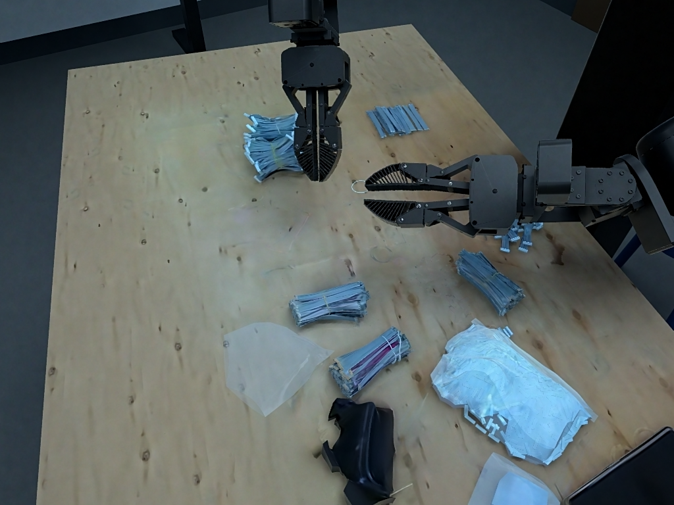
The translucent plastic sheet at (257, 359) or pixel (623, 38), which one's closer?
The translucent plastic sheet at (257, 359).

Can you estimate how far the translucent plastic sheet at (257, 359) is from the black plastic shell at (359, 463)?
Approximately 0.176 m.

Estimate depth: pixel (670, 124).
Approximately 0.509 m.

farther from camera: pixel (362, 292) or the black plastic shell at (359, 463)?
Pixel (362, 292).

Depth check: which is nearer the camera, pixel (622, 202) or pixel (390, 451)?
Pixel (622, 202).

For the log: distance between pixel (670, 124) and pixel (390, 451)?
Approximately 0.446 m.

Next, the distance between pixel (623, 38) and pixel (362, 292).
Approximately 0.549 m.

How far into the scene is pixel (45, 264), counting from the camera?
Approximately 1.715 m.

